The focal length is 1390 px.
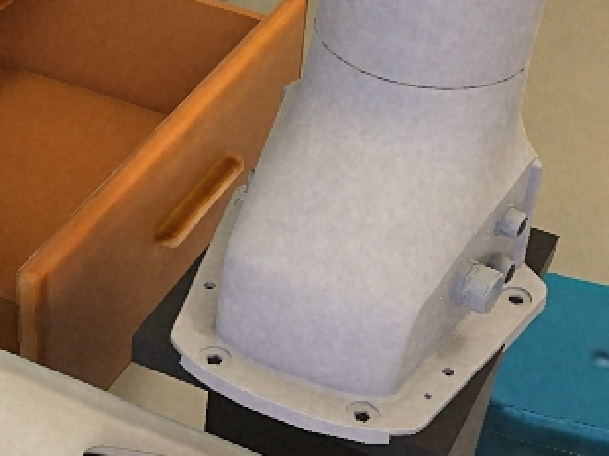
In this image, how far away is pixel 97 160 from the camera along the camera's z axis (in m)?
1.219

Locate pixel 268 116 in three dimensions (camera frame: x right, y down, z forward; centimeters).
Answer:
(-3.1, -9.3, 117.1)

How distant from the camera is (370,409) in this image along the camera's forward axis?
681 mm

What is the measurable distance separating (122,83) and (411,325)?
26.95 inches

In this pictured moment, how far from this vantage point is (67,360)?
0.920 metres

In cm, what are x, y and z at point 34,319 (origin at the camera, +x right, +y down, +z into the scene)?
(-16.9, 5.7, 86.0)

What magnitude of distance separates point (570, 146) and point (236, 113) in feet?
2.942

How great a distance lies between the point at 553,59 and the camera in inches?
81.83

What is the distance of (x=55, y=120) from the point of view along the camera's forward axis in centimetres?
126.3

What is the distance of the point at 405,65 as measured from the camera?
0.665 metres

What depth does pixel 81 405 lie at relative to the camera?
690 millimetres

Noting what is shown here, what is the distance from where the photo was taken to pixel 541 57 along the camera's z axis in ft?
6.823

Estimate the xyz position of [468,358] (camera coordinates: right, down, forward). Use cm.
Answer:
(8.3, 6.7, 71.8)

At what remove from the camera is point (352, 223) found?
2.207ft
